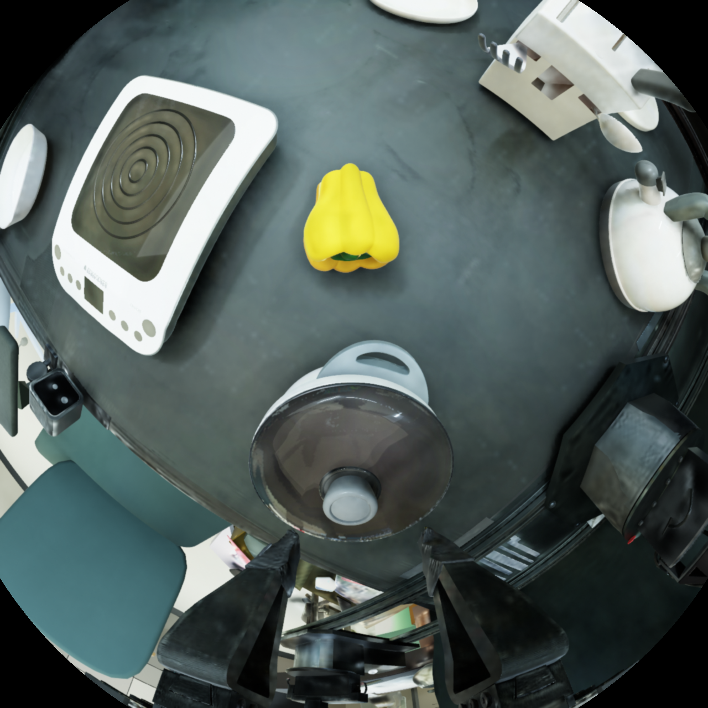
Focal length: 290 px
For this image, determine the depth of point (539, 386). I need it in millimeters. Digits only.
202

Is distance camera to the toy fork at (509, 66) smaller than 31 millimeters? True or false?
false

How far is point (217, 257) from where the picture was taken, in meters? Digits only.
0.17

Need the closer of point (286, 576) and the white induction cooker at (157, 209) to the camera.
point (286, 576)

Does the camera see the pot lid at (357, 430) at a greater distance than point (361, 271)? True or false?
false

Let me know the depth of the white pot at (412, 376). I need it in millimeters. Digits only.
145

